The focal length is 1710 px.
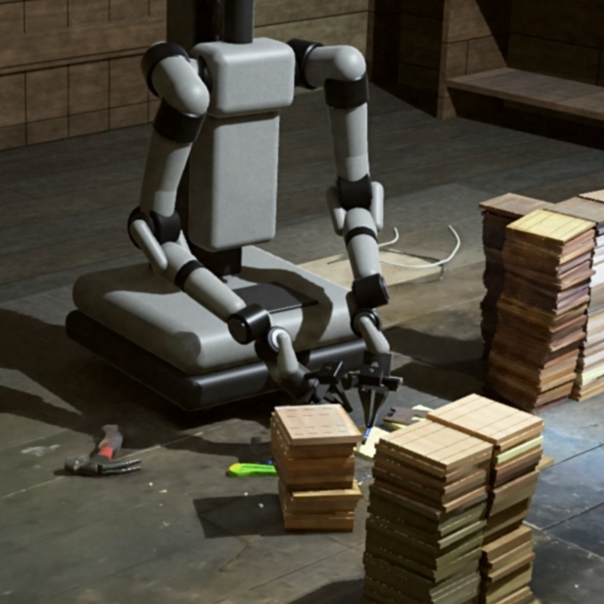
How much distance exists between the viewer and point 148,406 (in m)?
3.419

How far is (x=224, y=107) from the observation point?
3.282 meters

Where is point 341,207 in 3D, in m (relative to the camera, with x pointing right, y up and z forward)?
(0.080, 0.192, 3.453)

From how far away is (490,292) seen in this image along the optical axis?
3.664 m

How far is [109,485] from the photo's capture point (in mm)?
3065

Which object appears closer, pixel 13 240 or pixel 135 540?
pixel 135 540

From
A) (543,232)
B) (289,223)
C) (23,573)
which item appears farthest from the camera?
(289,223)

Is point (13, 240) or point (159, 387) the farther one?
point (13, 240)

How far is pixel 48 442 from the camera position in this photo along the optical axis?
323.5 cm

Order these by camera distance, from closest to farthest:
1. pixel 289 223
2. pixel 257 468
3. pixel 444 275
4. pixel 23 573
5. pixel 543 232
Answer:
pixel 23 573
pixel 257 468
pixel 543 232
pixel 444 275
pixel 289 223

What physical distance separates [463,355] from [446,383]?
6.92 inches

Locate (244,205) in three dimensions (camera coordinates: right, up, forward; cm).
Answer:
(-11.5, 19.3, 341.6)

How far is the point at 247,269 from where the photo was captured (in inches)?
143.15

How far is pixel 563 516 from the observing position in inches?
118.89

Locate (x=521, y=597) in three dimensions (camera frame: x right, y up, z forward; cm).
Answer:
(35.0, -47.0, 271.0)

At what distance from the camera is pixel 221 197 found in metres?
3.376

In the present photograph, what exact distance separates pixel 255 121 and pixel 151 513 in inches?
33.36

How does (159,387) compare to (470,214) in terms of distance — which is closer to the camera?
(159,387)

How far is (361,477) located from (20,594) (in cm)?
73.2

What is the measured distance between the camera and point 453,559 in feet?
8.410

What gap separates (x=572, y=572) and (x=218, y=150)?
3.590ft

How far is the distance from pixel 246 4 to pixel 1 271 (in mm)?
1200

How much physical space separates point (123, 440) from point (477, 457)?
0.945 metres
